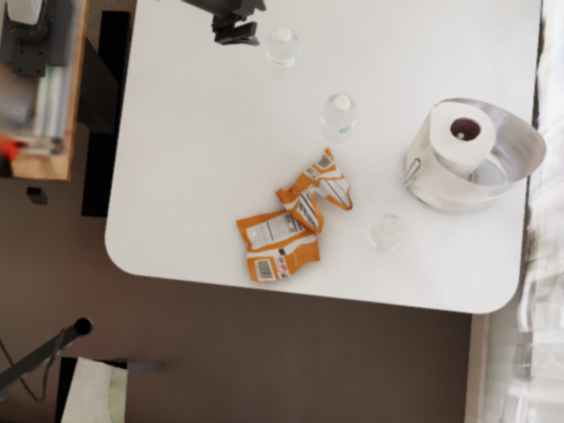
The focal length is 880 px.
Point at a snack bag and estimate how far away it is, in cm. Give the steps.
Location: (271, 250)
Endpoints: (246, 252), (316, 234)
Apparent size = sqrt((316 - 246)^2 + (252 - 234)^2) = 72 px
Real size: about 13.7 cm
Depth = focal length * real size / apparent size = 880 * 13.7 / 72 = 167.4 cm
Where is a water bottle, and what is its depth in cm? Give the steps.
Location: (283, 61)
Endpoints: (266, 53), (300, 53)
Apparent size = 300 - 266 = 34 px
Real size: about 6.5 cm
Depth = focal length * real size / apparent size = 880 * 6.5 / 34 = 168.2 cm
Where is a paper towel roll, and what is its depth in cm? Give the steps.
Location: (455, 158)
Endpoints: (420, 128), (514, 185)
Apparent size = sqrt((514 - 420)^2 + (185 - 128)^2) = 110 px
Real size: about 18.5 cm
Depth = focal length * real size / apparent size = 880 * 18.5 / 110 = 148.0 cm
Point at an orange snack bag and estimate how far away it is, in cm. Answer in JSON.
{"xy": [320, 174], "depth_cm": 166.5}
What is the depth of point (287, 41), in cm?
157.5
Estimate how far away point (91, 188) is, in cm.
246.5
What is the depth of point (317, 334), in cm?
244.8
